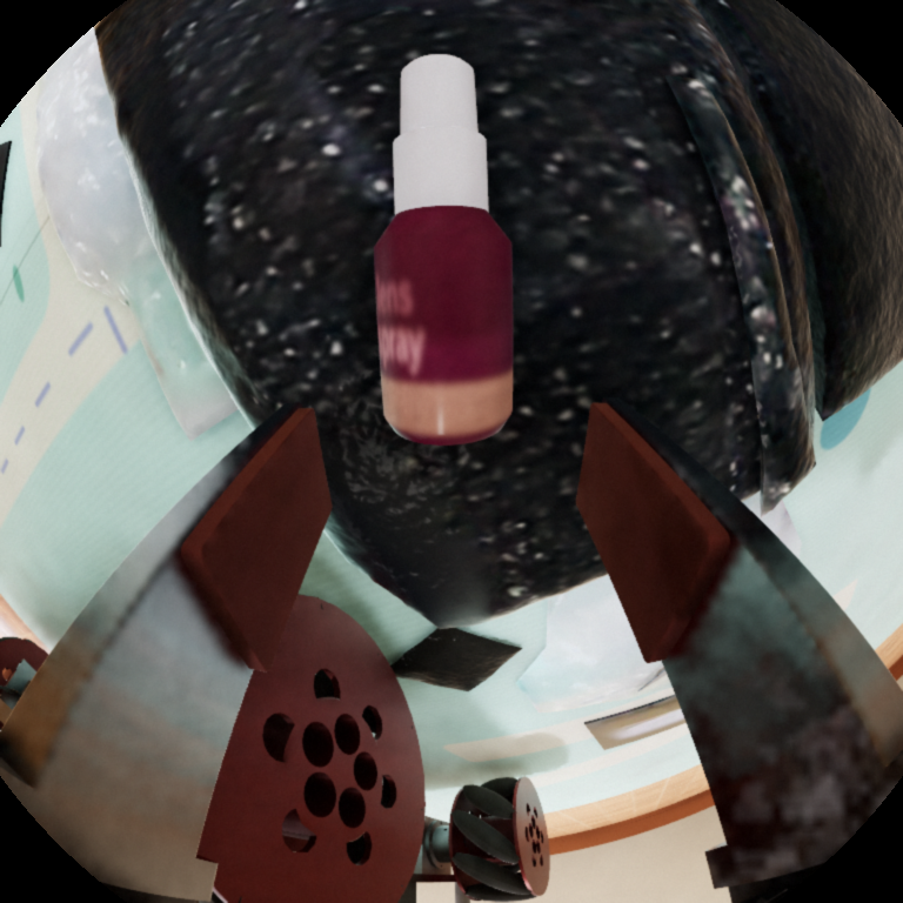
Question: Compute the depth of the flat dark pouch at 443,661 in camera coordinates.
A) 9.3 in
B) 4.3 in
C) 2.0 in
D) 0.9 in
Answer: A)

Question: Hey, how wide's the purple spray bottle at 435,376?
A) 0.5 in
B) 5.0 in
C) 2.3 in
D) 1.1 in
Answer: D)

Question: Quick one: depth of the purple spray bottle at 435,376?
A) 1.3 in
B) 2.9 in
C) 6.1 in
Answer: B)

